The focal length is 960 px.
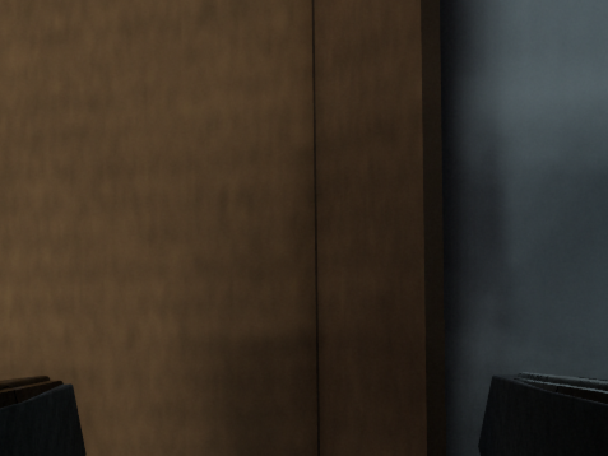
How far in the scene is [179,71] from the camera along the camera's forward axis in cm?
13.6

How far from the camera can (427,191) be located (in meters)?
0.106

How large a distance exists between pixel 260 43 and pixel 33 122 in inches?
1.50

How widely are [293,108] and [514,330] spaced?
0.041 meters

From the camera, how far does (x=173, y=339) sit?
13.3cm

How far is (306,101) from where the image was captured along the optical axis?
0.422ft

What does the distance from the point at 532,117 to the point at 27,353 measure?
0.080 meters

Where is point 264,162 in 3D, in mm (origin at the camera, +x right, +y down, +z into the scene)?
(-5, -9, 130)

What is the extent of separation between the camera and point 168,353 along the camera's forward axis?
0.438 ft

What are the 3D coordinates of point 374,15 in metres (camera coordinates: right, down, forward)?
(0.008, -0.025, 0.116)

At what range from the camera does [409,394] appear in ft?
0.349

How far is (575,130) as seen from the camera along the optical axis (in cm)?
11.9

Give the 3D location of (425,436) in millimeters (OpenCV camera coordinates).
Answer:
(13, 23, 104)

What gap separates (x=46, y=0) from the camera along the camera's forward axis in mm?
145

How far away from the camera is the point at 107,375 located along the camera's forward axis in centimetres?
13.7

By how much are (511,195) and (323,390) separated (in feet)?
0.112
